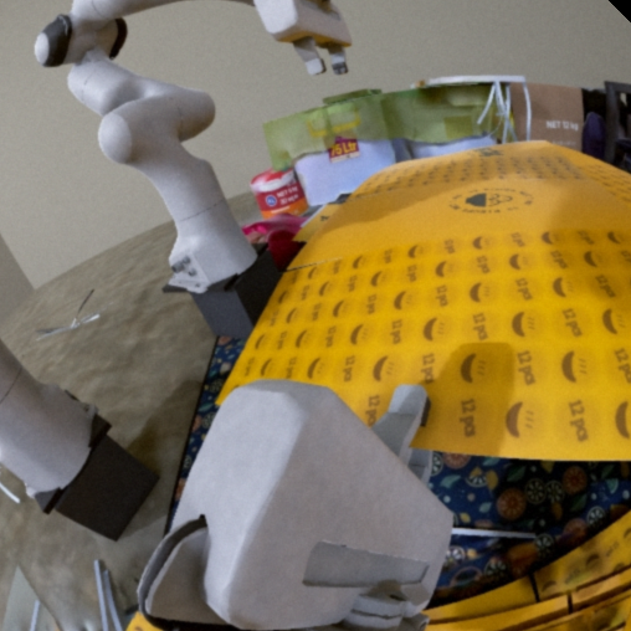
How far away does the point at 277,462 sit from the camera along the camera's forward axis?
2.56 inches

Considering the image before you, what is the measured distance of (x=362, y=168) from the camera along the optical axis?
1.147 metres

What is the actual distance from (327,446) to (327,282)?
240 millimetres

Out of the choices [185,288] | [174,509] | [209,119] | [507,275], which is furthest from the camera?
[185,288]

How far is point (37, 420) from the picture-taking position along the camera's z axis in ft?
0.848

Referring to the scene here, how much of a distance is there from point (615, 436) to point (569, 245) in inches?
5.71

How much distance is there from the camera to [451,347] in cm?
17.6

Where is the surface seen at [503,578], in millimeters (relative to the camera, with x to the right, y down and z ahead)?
(208, 274, 204)

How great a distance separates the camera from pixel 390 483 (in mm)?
101

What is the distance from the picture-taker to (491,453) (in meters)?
0.122

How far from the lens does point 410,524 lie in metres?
0.117

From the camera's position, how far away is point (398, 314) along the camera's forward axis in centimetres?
22.0

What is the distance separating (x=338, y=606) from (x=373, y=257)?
269 millimetres

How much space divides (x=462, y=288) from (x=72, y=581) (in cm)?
66.0

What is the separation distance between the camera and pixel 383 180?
51.9 cm

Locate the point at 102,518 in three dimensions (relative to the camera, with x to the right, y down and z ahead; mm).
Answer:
(-306, 295, 308)

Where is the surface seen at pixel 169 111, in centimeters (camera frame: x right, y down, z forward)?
(-23.7, -34.6, 40.4)

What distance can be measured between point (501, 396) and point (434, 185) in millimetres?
357

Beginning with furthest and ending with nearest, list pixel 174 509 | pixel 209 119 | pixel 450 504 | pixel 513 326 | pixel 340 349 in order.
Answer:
1. pixel 209 119
2. pixel 174 509
3. pixel 450 504
4. pixel 340 349
5. pixel 513 326

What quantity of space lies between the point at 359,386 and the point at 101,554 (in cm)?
49.6

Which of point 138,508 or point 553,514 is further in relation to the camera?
point 138,508

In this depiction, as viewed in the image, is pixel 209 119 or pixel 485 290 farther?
pixel 209 119
